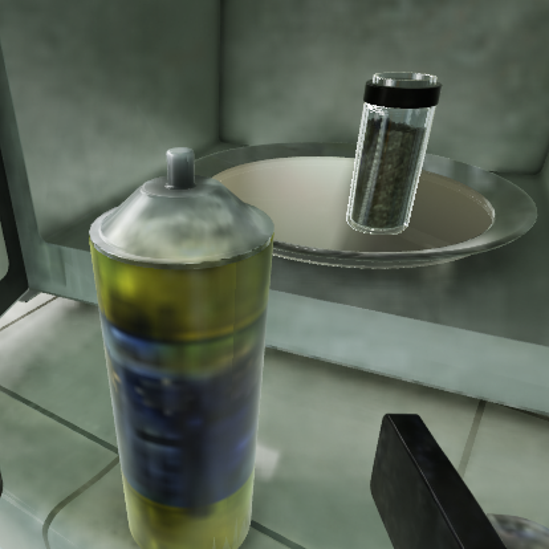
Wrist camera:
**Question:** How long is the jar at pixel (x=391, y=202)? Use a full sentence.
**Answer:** Taking its longest dimension, the jar at pixel (x=391, y=202) measures about 3 inches.

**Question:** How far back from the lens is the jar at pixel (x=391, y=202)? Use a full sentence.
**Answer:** In this image, the depth of the jar at pixel (x=391, y=202) is roughly 13 inches.

